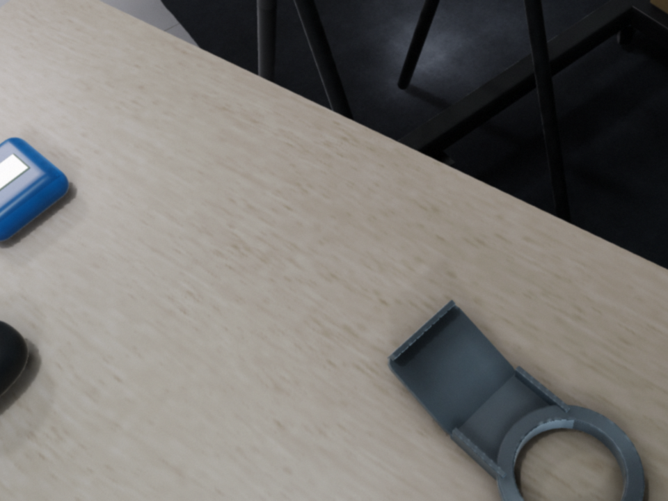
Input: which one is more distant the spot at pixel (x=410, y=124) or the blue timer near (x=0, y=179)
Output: The spot at pixel (x=410, y=124) is farther.
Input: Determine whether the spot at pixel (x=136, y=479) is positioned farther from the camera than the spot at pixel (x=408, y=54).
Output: Nope.
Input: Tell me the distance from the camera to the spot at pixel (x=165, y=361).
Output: Its depth is about 43.6 cm.
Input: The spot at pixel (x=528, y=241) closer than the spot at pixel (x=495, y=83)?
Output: Yep.
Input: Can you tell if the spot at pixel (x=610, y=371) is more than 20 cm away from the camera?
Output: Yep.
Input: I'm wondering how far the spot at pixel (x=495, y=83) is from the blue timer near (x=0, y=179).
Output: The distance is about 103.9 cm.
